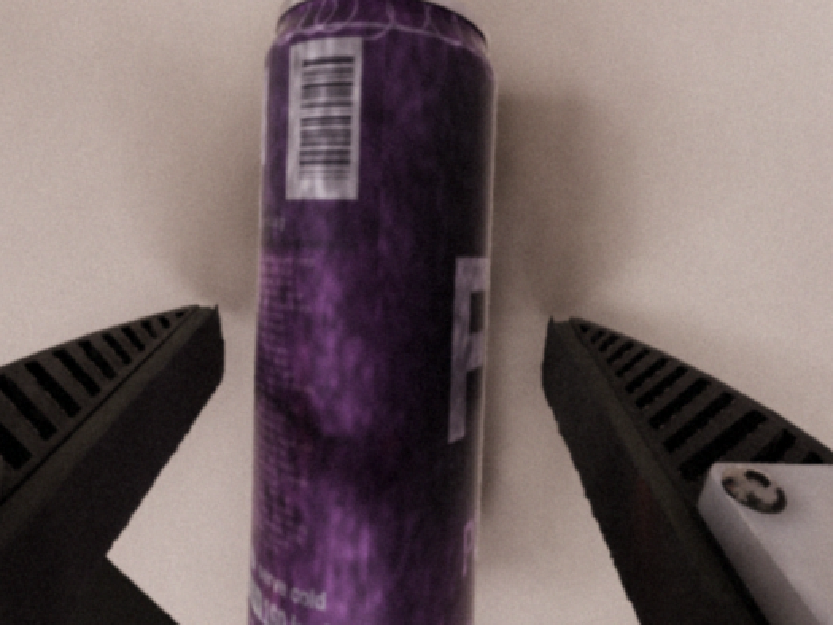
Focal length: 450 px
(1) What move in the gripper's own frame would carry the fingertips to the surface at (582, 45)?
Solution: Right by 6.2 centimeters, up by 7.9 centimeters, forward by 5.1 centimeters.
